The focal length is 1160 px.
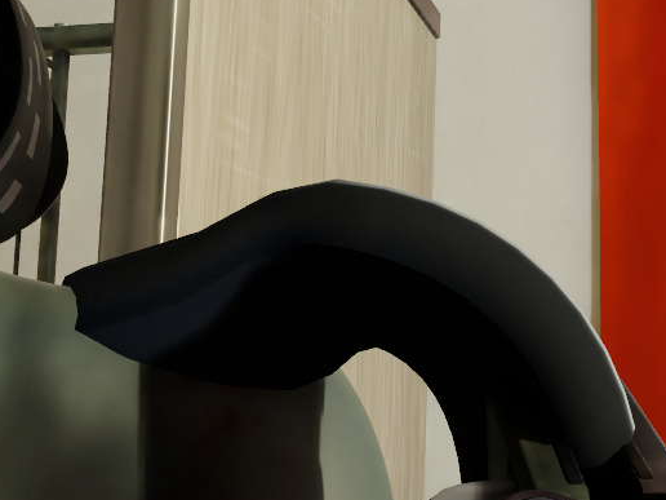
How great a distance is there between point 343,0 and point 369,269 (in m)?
0.295

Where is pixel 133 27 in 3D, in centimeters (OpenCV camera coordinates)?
(-5.1, -5.6, 29.5)

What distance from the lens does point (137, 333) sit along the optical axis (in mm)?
156

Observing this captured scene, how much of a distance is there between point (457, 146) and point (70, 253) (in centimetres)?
39.4

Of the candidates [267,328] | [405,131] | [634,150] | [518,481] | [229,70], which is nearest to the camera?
[518,481]

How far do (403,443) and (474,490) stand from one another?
0.391m

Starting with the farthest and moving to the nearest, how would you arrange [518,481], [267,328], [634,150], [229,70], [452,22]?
[452,22] > [634,150] > [229,70] > [267,328] > [518,481]

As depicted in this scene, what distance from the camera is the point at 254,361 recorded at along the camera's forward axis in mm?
193

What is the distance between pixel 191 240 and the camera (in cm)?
14.8

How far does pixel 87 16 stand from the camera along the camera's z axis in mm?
1157

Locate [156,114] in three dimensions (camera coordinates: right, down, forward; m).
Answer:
(-0.044, -0.034, 0.290)

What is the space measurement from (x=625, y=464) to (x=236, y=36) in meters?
0.221

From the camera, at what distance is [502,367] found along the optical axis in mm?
159

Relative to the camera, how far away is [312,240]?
0.485 ft

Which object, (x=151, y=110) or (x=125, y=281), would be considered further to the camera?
(x=151, y=110)

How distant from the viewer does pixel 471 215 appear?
3.321 ft

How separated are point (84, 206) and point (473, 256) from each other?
1.024 meters

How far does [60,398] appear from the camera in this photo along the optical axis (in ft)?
0.486

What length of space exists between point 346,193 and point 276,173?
217 mm

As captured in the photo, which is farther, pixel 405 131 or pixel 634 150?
pixel 634 150

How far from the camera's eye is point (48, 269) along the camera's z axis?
2.049ft

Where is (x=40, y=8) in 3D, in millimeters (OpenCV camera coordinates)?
(-295, -244, 1175)

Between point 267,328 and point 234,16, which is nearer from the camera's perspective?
point 267,328
